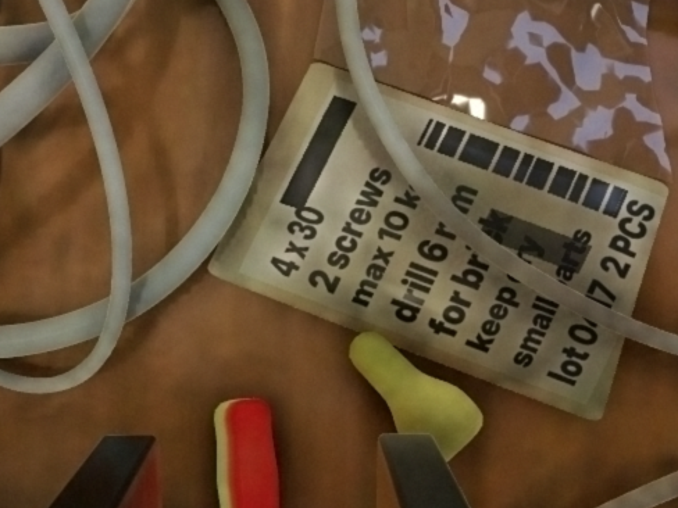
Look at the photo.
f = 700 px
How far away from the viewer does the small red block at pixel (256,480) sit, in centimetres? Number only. 12.2
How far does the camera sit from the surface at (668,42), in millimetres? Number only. 146
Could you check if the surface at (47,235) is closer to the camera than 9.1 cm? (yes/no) no
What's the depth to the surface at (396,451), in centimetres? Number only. 8.4
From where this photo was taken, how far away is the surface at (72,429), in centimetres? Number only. 13.3
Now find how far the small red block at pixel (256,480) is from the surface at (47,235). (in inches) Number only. 2.6
